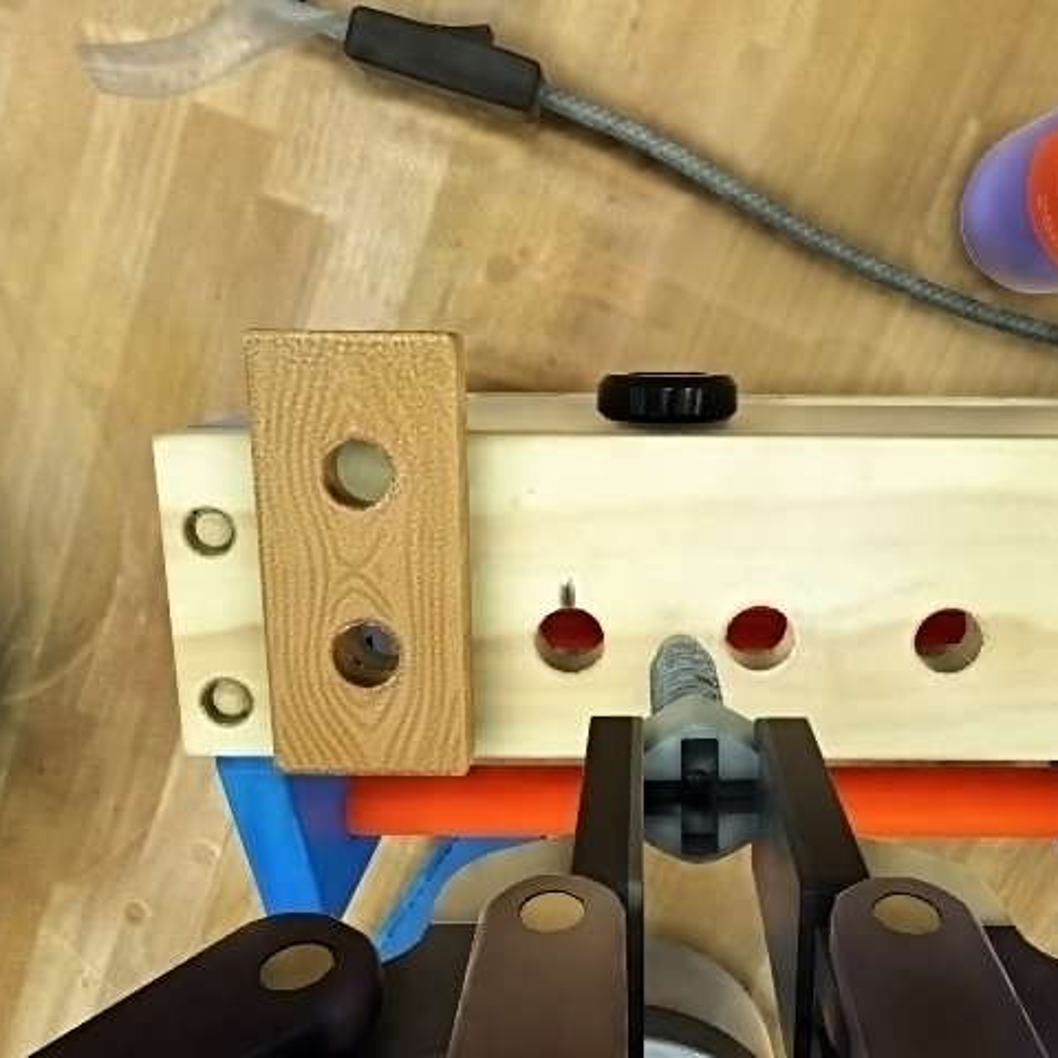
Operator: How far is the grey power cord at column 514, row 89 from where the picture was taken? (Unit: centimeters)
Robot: It's 26.7 centimeters away.
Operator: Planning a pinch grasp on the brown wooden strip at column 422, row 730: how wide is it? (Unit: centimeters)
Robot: 4.1 centimeters or so.
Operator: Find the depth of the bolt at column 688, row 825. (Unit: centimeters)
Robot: Depth: 11.9 centimeters.
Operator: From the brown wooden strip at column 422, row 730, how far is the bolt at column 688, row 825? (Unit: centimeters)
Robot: approx 8.6 centimeters
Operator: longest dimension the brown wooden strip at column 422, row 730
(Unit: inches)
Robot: Roughly 3.5 inches at its longest.
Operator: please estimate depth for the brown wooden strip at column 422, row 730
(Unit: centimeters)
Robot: The brown wooden strip at column 422, row 730 sits about 18.8 centimeters away.
